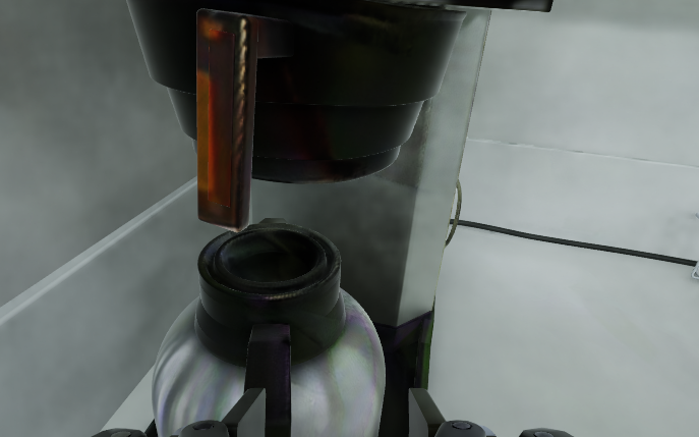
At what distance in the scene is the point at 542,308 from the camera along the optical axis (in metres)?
0.54

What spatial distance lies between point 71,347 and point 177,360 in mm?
105

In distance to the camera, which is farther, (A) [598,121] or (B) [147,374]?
(A) [598,121]

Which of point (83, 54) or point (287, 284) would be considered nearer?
point (287, 284)

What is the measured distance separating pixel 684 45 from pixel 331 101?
636 millimetres

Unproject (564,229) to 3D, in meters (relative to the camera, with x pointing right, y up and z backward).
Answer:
(0.356, -0.018, -0.703)

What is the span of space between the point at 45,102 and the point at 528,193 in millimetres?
641

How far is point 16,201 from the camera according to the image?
0.26 metres

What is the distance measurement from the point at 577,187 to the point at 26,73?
2.272 feet

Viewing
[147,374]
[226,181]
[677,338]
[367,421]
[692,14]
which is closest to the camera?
[226,181]

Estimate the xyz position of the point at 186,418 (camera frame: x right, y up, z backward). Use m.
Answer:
(-0.093, -0.114, -0.244)

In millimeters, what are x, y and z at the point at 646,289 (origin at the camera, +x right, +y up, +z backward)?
(418, -100, -598)

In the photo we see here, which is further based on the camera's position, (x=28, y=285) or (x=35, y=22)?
(x=28, y=285)

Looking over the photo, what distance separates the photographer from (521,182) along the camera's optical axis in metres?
0.68

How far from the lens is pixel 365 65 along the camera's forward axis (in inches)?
6.44

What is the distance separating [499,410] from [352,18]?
380mm

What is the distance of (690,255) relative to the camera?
68.1 centimetres

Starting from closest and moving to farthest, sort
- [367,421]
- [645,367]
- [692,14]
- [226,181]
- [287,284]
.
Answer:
[226,181], [287,284], [367,421], [645,367], [692,14]

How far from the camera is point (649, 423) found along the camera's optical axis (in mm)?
399

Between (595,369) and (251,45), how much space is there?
0.49 meters

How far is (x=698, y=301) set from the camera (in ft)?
1.91

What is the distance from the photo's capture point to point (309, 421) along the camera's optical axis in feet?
0.80

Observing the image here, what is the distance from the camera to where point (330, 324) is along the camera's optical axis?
0.27m
